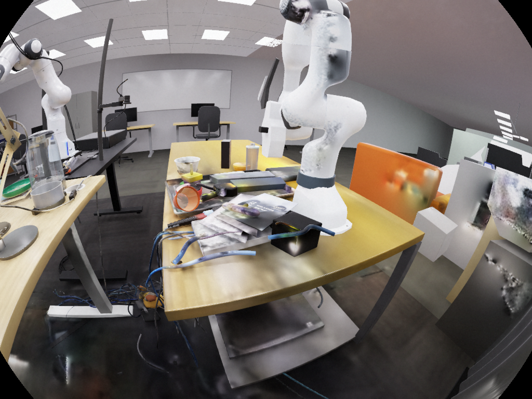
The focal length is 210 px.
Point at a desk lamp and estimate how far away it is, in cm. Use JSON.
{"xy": [31, 233], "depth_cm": 27.4}
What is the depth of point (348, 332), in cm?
90.3
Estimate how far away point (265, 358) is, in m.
0.773
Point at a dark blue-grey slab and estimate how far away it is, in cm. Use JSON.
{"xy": [274, 183], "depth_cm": 87.0}
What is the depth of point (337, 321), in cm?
97.6
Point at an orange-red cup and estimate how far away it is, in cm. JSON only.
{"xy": [185, 200], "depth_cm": 66.1}
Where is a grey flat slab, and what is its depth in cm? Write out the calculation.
Position in the image: (213, 177)
Endpoints: (209, 179), (273, 175)
Size in the image = sqrt((273 - 209)^2 + (179 - 175)^2) = 64 px
Physical size ≈ 29.0 cm
Depth = focal length * physical size / size in the image = 210 * 29.0 / 64 = 95.2 cm
